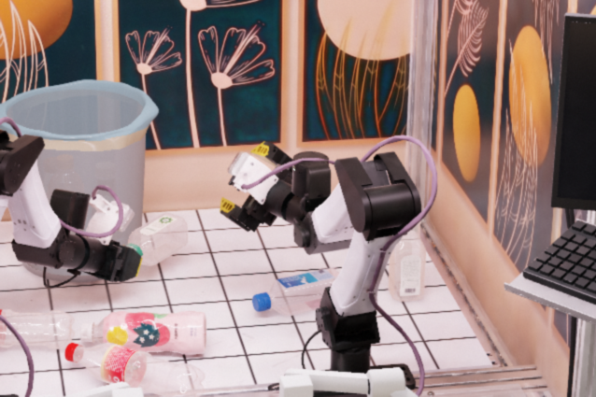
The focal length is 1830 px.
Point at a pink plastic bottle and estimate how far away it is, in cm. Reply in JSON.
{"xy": [148, 337], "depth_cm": 294.8}
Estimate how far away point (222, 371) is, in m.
2.932
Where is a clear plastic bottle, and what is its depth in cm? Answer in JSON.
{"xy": [138, 373], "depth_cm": 282.9}
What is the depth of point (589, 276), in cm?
241.7
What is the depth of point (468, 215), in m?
3.349
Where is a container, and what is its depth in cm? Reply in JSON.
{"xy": [120, 120], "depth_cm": 331.7}
